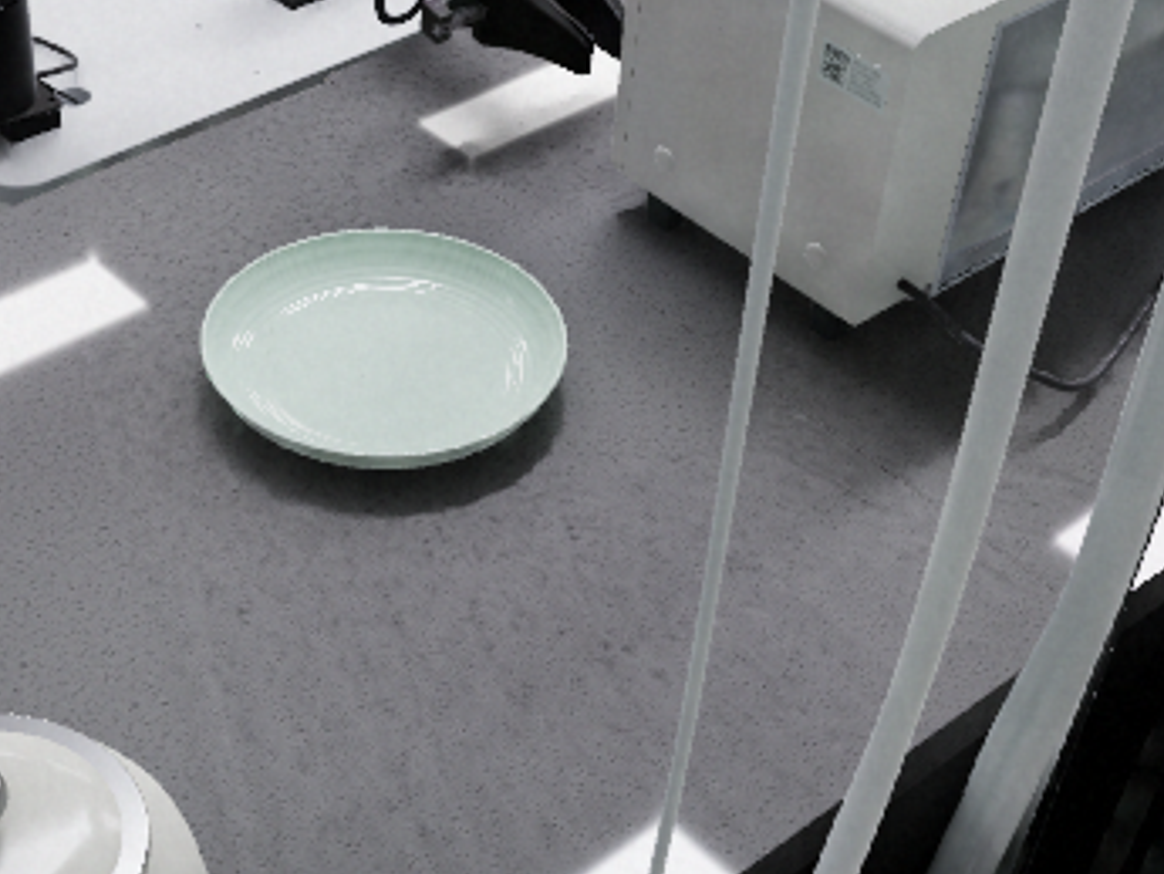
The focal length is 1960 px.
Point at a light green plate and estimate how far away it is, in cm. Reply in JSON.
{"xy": [447, 389], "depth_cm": 105.4}
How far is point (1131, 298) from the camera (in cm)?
115.3
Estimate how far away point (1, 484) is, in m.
0.989
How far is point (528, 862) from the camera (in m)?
0.841
